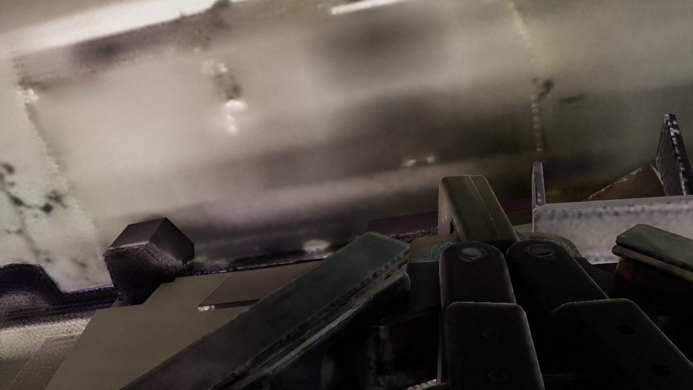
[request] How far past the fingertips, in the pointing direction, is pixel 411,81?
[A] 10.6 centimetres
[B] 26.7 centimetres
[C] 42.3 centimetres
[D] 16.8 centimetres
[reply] A
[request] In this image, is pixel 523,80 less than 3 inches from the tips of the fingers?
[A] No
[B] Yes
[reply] A
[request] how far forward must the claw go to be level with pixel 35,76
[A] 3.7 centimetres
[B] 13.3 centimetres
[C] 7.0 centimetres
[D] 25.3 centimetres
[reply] B
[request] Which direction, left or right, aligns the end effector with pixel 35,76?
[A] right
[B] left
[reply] B
